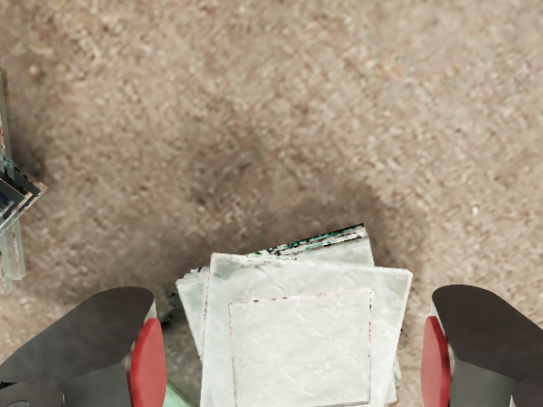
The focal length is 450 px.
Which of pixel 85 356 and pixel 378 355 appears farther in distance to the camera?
pixel 378 355

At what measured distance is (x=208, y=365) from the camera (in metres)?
0.212

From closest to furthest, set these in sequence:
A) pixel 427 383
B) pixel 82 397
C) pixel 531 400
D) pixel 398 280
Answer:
pixel 531 400 → pixel 82 397 → pixel 427 383 → pixel 398 280

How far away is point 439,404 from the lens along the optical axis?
0.434ft

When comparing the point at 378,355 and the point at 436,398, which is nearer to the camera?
the point at 436,398

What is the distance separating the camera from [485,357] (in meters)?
0.124

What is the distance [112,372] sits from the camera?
0.130 meters

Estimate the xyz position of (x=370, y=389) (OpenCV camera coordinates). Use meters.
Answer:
(0.047, 0.089, 0.210)

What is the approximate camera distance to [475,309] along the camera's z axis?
148 mm

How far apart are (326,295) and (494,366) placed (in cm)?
8.3

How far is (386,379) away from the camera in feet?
0.707

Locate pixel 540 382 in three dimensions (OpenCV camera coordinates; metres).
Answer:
(0.070, 0.046, 0.111)

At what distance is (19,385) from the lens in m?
0.121

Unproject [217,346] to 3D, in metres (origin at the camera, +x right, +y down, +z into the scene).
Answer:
(-0.025, 0.066, 0.209)

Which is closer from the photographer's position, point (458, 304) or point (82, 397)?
point (82, 397)

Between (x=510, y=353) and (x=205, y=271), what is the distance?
131 millimetres

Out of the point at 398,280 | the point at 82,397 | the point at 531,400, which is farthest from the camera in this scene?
the point at 398,280

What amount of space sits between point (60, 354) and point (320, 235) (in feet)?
0.384

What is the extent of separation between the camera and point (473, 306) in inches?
5.91

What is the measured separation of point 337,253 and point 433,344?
6.6 cm

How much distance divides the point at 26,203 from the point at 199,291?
0.084m

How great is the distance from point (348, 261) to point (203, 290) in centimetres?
6.7

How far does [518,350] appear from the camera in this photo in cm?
12.7
